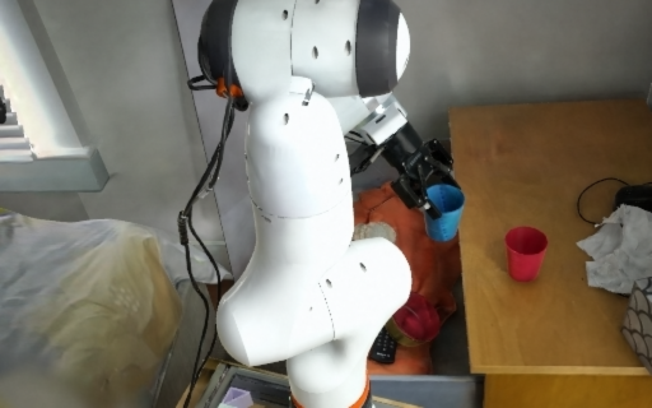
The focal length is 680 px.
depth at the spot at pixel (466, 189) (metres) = 1.51
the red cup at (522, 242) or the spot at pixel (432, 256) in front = red cup at (522, 242)
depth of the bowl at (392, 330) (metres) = 1.44
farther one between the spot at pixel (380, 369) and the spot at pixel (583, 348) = spot at pixel (380, 369)
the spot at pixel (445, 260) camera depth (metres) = 1.65
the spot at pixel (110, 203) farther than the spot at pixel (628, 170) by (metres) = 0.77
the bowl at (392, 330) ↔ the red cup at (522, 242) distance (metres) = 0.33
